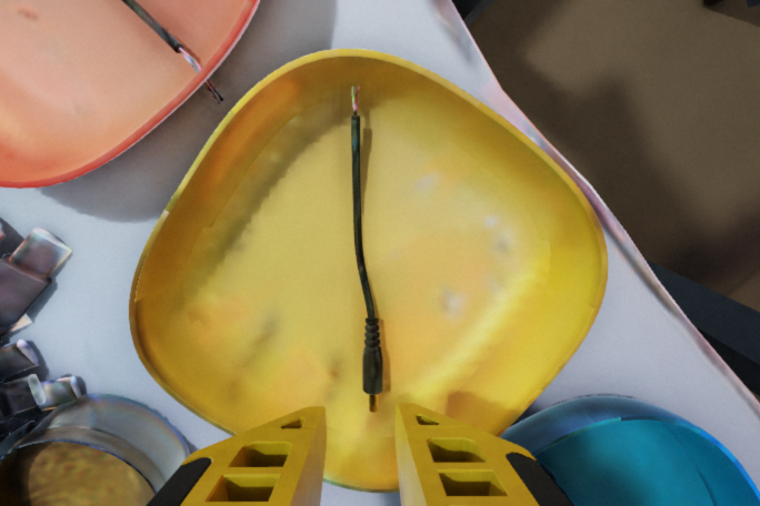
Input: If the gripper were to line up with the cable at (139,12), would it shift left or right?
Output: left
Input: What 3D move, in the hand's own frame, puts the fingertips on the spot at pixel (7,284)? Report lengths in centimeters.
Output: 13.7 left; 1.6 up; 5.3 forward
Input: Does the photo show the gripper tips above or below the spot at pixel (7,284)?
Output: below
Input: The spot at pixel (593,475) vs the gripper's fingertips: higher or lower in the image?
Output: lower
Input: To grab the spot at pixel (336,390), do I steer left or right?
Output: left
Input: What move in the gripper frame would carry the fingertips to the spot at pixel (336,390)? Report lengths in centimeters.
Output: 1.2 left; 3.6 down; 5.3 forward
